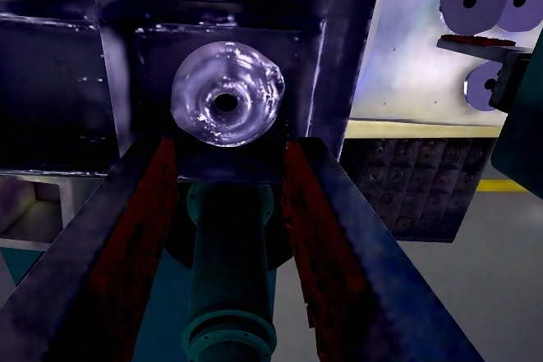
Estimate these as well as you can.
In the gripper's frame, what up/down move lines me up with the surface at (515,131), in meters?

down: 0.014 m

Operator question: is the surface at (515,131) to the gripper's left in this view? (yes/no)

no

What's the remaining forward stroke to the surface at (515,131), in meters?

0.058 m

